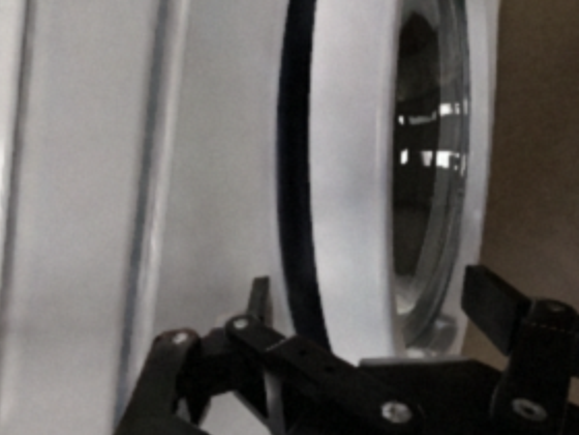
Q1. For the fingertips to meet the washer door @ [412, 148], what sideways, vertical and forward/back shift is required? (Unit: centimetres) A rough figure will do.
A1. right by 15, then up by 3, then forward by 39

Q2. Which is closest to the gripper fingers — the spot at pixel [470, 15] or the spot at pixel [367, 11]?
A2. spot at pixel [367, 11]

Q3. Say the depth of the spot at pixel [284, 139]. (Unit: centimetres) A rough figure will do.
A3. 19

Q4. distance left right from fingers to the spot at pixel [284, 139]? (Unit: centimetres) A rough figure will do.
A4. left by 4

Q5. How far is the spot at pixel [284, 139] displaced vertically from the end effector's aim, in the end effector frame? (Unit: centimetres) A rough figure will do.
A5. up by 6

